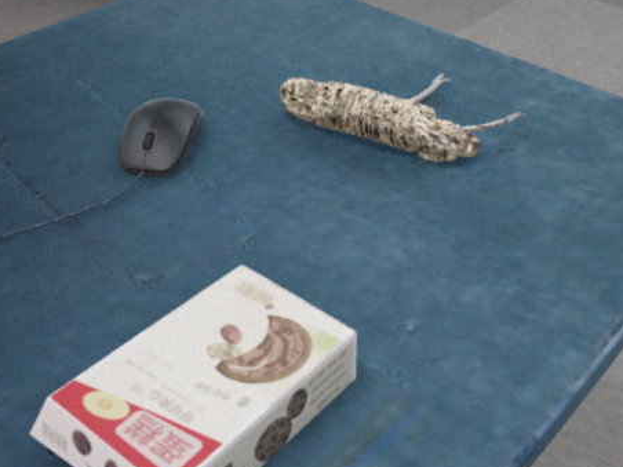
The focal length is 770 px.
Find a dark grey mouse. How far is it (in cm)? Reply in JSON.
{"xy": [152, 139], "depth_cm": 65.8}
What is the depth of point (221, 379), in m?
0.446
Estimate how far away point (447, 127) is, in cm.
67.2
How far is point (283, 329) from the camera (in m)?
0.476
